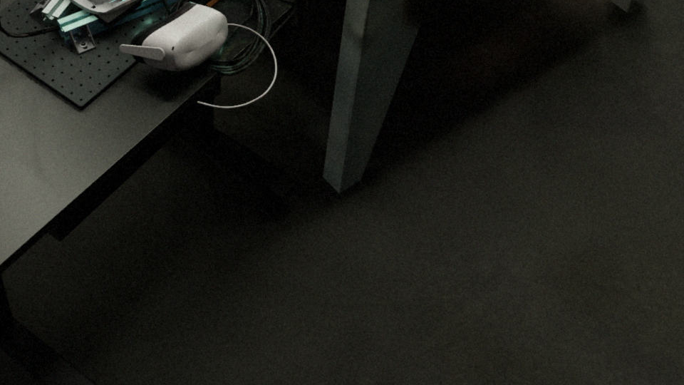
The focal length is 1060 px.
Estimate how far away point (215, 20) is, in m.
2.016
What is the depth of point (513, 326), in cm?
251.9
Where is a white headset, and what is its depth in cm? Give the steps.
Position in the image: (171, 50)
Endpoints: (144, 64), (223, 14)
Span in pixels = √((223 − 144)² + (64 − 14)²) = 93 px
True span ≈ 17.9 cm
Distance = focal length × true span / span in pixels = 1060 × 17.9 / 93 = 204.0 cm
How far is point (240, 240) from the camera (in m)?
2.673
